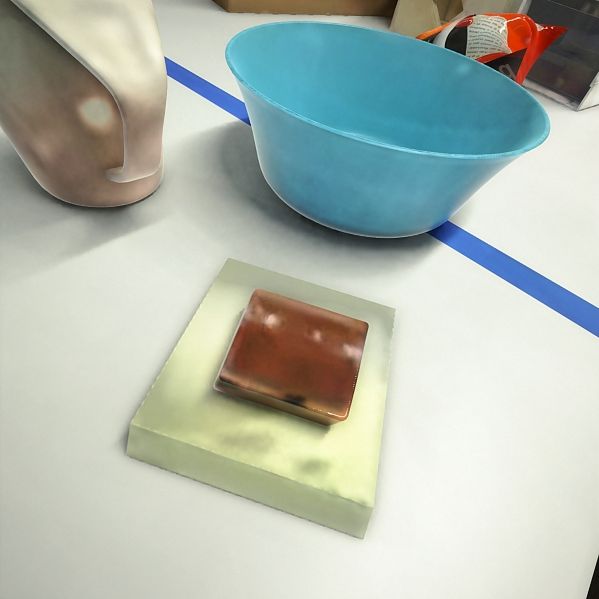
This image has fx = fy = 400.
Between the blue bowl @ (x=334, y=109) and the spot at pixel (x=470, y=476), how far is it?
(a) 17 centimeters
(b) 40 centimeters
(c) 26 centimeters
c

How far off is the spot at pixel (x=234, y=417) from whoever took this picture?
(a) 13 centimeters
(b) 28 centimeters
a

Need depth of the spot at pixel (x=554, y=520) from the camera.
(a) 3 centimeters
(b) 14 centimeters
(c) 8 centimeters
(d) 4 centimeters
b

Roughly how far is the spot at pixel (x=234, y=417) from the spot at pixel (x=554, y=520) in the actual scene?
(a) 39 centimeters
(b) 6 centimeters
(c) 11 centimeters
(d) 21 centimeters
c

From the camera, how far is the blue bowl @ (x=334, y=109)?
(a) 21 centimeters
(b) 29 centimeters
b

